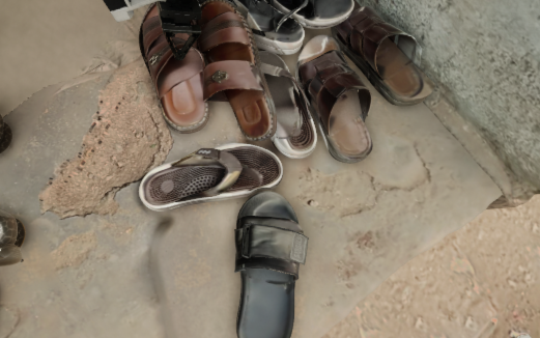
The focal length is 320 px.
**Question:** how far away is the brown white flip flop at (187, 189) from the camera in this shot
**Answer:** 595 millimeters

**Question:** What's the depth of the dark sandal at (353, 33) in this frame?
**Answer:** 662 millimeters

**Question:** depth from camera for the point at (172, 255)
**Answer:** 589 millimeters

**Question:** how far away is the slide at (262, 290) from the camera in this shot
**Answer:** 562 millimeters

**Question:** From where this photo was taken, how far away is the brown sandal at (236, 63)?
**Answer:** 576 millimeters

